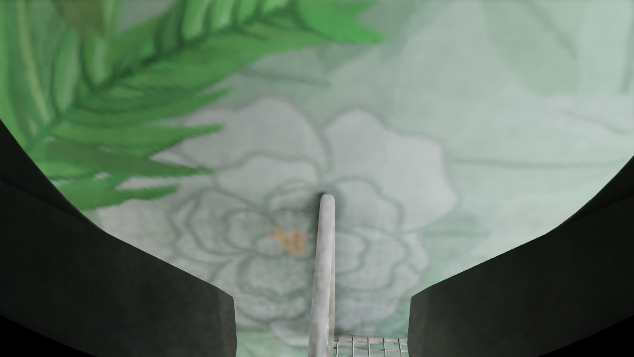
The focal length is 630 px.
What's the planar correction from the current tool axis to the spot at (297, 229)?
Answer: left: 6 mm, down: 17 mm
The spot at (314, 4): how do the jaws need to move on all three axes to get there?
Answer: left: 1 mm, up: 48 mm, forward: 43 mm
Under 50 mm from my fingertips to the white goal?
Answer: yes
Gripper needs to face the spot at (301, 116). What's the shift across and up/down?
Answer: left: 5 mm, up: 20 mm
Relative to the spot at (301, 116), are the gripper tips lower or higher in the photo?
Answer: lower
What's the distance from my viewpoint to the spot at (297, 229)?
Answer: approximately 177 mm
